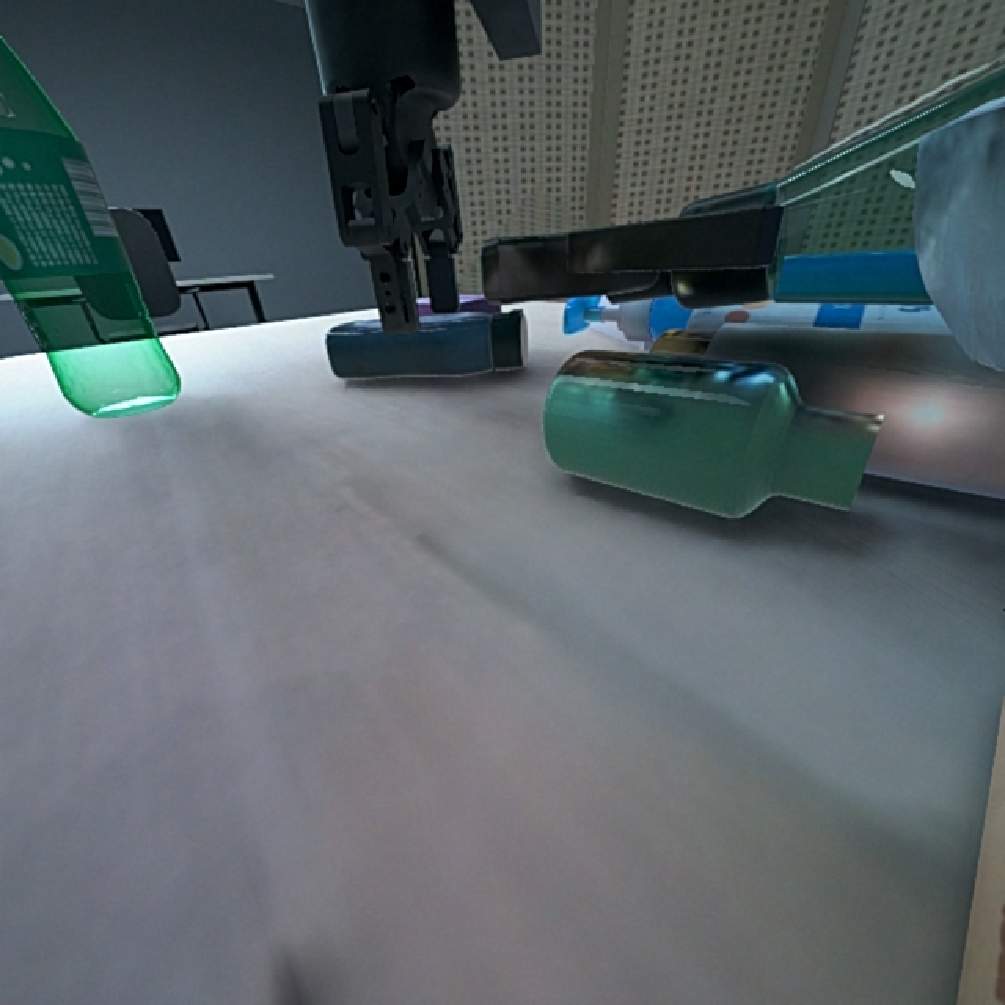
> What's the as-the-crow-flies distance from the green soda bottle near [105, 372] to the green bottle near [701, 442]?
31.8 cm.
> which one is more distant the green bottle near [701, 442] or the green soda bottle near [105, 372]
The green soda bottle.
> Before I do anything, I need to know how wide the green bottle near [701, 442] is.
4.0 cm.
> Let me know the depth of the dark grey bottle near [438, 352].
27.6 cm.
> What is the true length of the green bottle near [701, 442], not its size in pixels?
6.5 cm.
